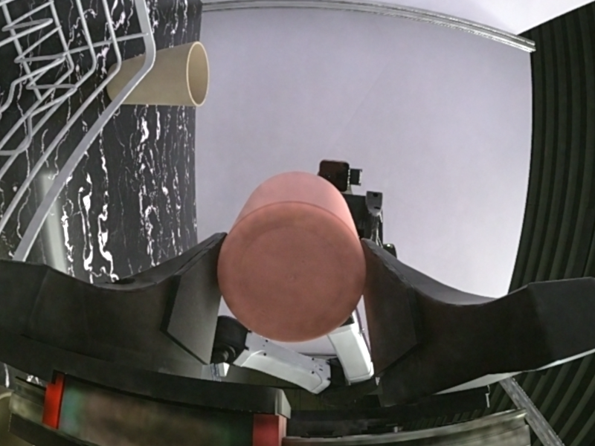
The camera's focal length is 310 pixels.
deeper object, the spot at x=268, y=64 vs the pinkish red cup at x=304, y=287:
the spot at x=268, y=64
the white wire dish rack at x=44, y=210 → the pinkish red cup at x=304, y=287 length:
6 inches
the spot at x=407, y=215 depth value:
32 inches
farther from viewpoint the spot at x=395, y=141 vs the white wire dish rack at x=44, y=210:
the spot at x=395, y=141
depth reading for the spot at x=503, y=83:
28 inches
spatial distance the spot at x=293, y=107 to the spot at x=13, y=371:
30 inches
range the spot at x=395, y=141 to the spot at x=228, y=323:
23 inches
